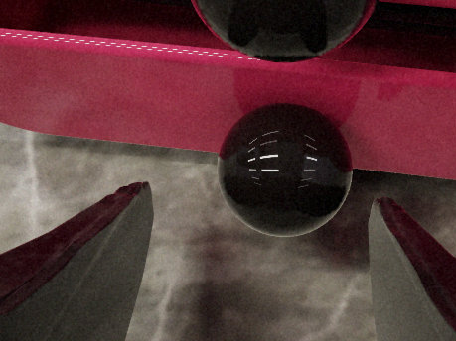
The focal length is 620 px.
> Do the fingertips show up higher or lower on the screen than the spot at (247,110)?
In the picture, the fingertips appear lower than the spot at (247,110).
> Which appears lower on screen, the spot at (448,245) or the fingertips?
The spot at (448,245) is lower in the image.
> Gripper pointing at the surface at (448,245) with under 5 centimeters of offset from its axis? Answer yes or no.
No
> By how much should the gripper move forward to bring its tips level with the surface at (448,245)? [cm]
The surface at (448,245): 0.8 centimeters.
